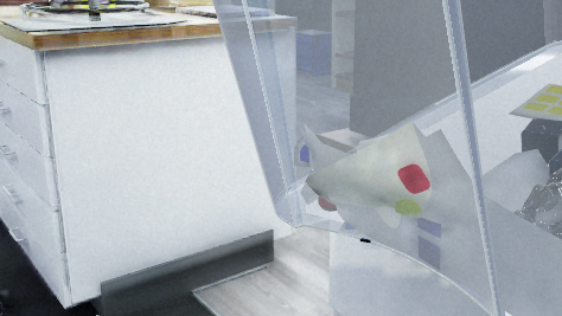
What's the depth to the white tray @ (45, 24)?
1.71 metres
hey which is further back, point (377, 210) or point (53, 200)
point (53, 200)
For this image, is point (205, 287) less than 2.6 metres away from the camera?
yep
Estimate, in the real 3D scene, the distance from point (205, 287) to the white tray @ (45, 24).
0.94 metres
